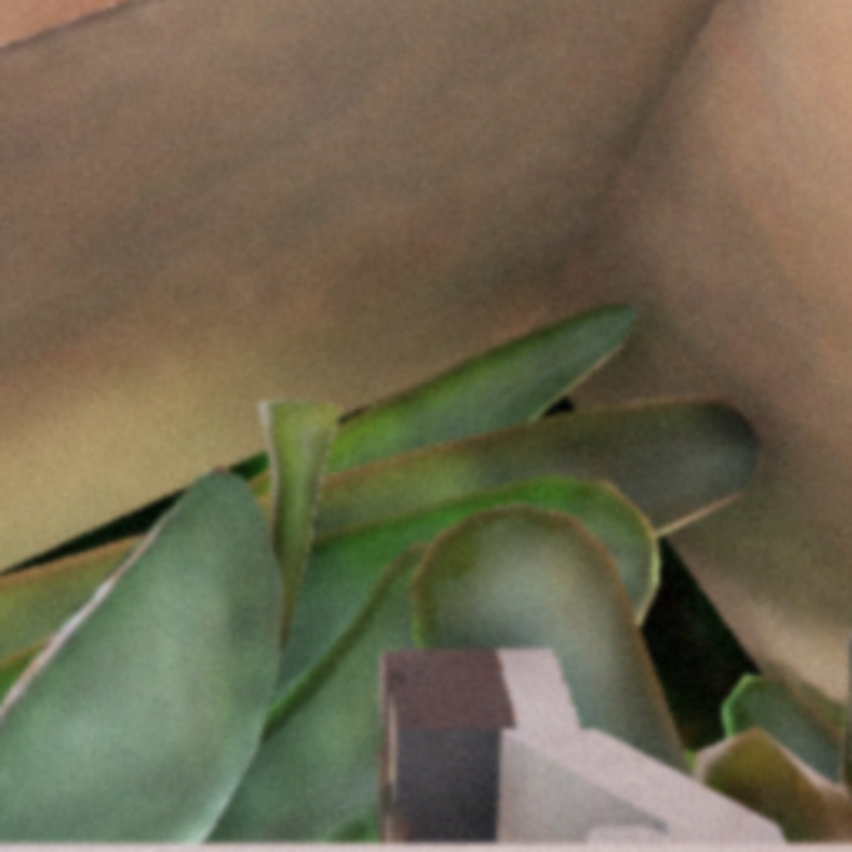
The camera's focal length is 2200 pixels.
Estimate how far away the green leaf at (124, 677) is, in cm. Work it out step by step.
Real span ≈ 2.1 cm
Opposite edges: (53, 635), (252, 755)
Span in the image = sqrt((252 - 53)^2 + (755 - 635)^2) = 232 px
Depth = focal length * real span / span in the image = 2200 * 2.1 / 232 = 19.9 cm
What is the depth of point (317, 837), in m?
0.20
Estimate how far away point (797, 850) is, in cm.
13.8
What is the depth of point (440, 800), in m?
0.17
